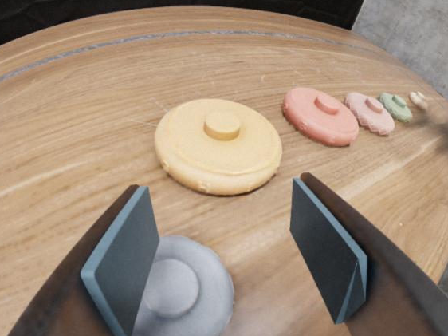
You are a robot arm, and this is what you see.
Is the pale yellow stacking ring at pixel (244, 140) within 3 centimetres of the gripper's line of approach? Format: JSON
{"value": true}
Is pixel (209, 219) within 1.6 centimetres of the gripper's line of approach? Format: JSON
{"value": false}
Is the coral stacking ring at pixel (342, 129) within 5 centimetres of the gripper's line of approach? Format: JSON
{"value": false}
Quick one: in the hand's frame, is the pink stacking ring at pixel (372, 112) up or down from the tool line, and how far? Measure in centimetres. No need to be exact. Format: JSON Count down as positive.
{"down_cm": -3}
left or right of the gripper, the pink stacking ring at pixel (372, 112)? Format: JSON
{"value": "right"}
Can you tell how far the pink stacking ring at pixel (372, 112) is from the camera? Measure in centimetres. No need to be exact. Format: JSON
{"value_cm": 24}
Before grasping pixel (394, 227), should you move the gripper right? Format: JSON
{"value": true}
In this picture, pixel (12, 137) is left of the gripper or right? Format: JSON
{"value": "left"}
